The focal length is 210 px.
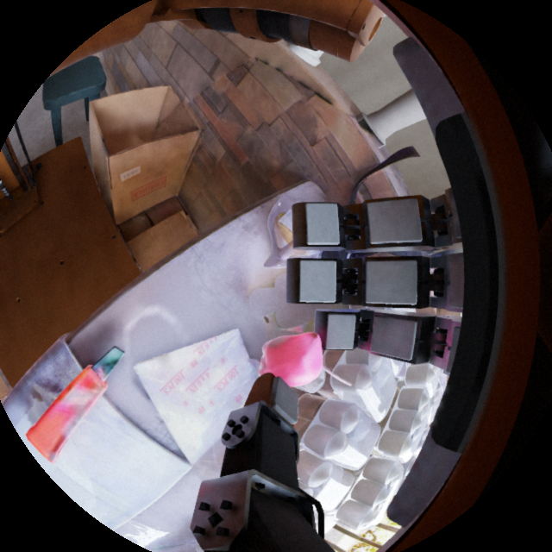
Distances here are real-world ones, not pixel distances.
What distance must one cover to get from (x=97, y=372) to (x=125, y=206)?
576mm

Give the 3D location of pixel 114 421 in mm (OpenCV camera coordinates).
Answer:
(-148, 133, 116)

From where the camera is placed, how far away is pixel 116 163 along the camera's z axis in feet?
1.04

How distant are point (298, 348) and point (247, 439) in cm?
6.8

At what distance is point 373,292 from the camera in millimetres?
117

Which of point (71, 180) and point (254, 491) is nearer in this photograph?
point (254, 491)

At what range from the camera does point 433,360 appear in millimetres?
98

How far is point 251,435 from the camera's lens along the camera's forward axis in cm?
6.8

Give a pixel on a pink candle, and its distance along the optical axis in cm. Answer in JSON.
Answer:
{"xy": [299, 352], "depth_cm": 12.3}

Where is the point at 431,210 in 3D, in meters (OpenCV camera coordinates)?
(0.099, -0.042, 0.102)

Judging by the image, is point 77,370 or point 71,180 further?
point 71,180

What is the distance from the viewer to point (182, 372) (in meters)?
0.17

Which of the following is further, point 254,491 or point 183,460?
point 183,460

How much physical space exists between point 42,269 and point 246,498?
68.1 cm

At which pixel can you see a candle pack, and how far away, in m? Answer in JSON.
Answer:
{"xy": [341, 422], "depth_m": 0.176}

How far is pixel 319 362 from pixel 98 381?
0.18 meters

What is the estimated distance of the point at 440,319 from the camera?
9.8 cm

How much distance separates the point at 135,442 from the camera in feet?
0.39

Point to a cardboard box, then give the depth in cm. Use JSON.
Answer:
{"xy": [139, 168], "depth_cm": 39.8}

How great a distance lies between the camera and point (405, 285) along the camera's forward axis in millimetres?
105
